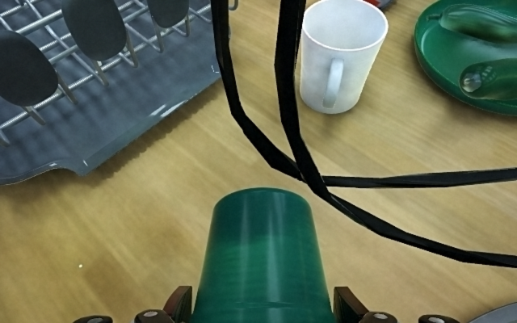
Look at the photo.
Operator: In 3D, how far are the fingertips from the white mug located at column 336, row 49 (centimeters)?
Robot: About 19.5cm.
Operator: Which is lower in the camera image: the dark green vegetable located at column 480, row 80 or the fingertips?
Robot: The fingertips.
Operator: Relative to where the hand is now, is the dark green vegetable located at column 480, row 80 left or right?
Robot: Right.
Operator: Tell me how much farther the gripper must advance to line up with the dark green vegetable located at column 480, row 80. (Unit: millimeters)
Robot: About 86mm.
